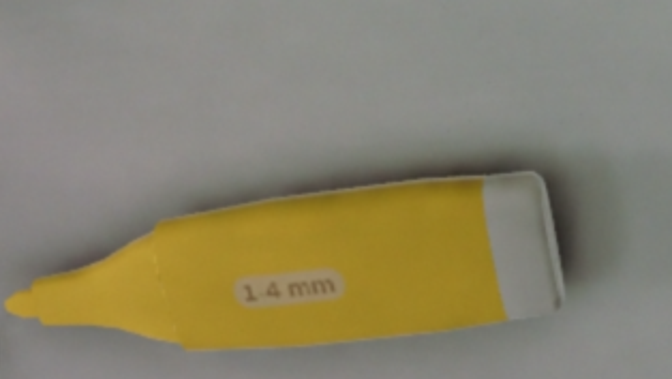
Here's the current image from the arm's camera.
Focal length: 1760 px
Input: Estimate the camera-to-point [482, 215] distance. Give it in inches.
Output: About 11.6 in.
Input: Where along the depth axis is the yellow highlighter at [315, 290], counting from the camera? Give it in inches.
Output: About 12.0 in.
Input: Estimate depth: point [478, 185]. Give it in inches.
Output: About 11.6 in.
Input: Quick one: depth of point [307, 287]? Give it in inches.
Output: About 12.0 in.
